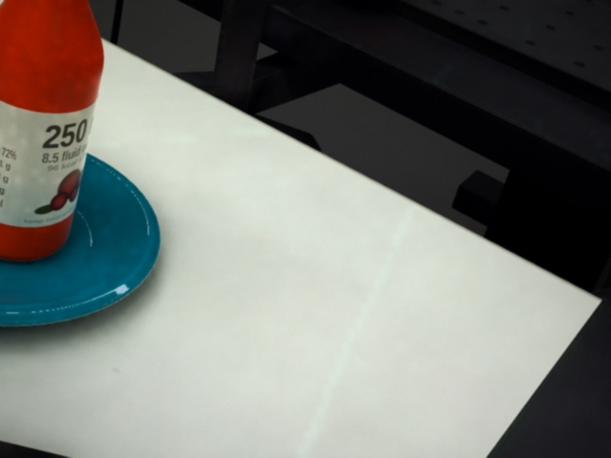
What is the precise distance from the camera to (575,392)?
0.307 m

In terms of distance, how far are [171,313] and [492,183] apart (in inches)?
55.51

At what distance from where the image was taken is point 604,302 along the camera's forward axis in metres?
0.346

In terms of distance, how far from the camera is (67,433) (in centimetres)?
25.5

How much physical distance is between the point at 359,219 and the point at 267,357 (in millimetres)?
82

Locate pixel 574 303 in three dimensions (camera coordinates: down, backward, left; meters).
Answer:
(0.025, -0.343, -0.092)

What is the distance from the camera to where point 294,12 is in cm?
47.5

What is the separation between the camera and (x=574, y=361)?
0.318 m

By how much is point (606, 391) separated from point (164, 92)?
0.202m

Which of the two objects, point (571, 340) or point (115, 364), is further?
point (571, 340)

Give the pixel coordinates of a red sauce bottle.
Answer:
(21, 45)

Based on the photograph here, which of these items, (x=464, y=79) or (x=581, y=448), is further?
(x=464, y=79)

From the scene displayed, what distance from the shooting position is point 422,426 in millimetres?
283

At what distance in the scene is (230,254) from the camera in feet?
1.067

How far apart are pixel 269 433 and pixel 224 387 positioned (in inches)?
0.77

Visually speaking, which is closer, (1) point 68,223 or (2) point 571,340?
(1) point 68,223

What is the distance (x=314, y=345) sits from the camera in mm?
300

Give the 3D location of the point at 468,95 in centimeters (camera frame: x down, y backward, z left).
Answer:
(-5.9, -44.3, -7.2)
